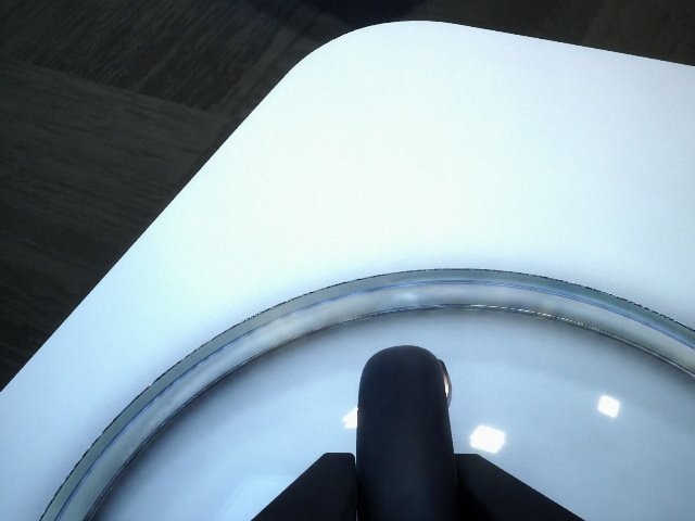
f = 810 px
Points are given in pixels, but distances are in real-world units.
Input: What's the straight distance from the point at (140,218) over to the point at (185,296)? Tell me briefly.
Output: I'd say 946 millimetres.
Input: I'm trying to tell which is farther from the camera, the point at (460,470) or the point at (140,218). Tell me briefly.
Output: The point at (140,218) is farther.
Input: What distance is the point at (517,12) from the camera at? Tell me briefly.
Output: The depth is 1288 millimetres.
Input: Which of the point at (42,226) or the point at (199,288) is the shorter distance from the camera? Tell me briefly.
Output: The nearer one is the point at (199,288).
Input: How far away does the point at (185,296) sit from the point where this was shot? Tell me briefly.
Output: 212 millimetres from the camera.
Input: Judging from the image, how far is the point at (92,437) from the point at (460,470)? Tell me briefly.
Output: Estimated: 118 millimetres.
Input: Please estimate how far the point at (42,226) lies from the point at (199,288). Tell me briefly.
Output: Just about 1011 millimetres.
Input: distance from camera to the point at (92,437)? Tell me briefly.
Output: Approximately 189 millimetres.
